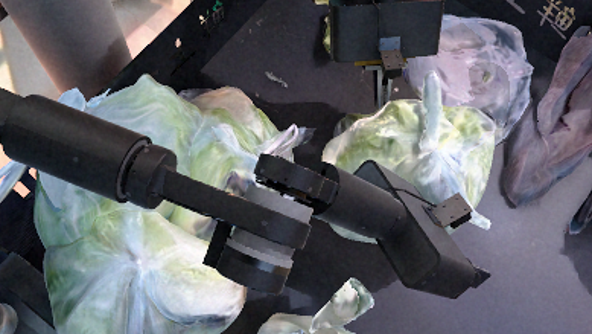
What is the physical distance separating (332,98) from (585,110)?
383 millimetres

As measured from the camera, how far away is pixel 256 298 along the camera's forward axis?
0.749m

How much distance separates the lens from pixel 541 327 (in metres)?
0.751

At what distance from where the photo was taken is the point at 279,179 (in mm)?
421

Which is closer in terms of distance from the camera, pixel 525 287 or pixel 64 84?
pixel 525 287

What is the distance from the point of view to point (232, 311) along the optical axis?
0.653 meters

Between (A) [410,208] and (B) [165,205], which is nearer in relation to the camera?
(A) [410,208]

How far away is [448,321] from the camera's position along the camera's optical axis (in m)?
0.748

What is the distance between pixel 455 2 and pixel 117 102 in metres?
0.623

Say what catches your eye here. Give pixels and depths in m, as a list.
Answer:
- bagged cabbage [152, 301]: 0.602 m
- purplish brown cloth [589, 93]: 0.842 m

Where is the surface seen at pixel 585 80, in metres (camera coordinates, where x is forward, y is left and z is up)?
(0.846, -0.440, 0.132)

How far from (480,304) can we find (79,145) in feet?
1.873

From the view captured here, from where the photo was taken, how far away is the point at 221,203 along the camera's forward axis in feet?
1.410

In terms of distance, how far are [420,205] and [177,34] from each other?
1.351 ft

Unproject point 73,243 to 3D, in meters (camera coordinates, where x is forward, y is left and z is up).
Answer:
(0.614, 0.245, -0.084)

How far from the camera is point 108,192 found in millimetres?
443

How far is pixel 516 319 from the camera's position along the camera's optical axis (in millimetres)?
753

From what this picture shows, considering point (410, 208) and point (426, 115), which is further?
point (426, 115)
